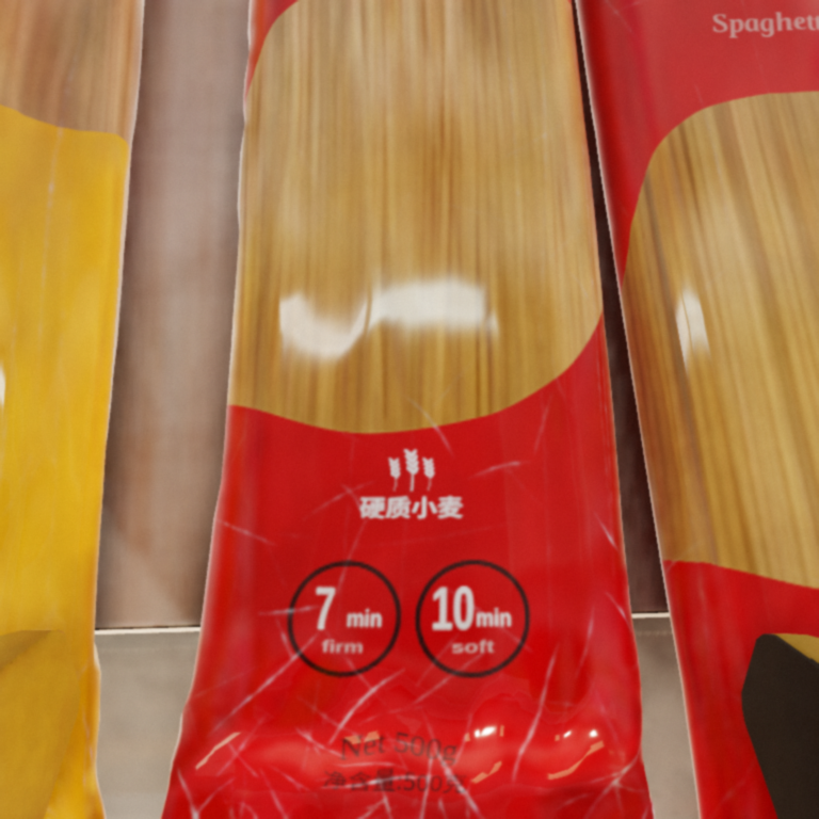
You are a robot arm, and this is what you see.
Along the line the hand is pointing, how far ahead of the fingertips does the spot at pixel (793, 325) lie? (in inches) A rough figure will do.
about 3 inches
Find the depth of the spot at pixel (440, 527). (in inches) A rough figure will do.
about 5 inches
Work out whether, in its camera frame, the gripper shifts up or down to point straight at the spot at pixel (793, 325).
up
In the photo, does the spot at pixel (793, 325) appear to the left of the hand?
no
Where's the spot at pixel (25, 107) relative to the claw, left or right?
left
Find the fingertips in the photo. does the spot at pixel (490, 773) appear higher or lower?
lower
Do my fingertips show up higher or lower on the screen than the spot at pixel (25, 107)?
lower
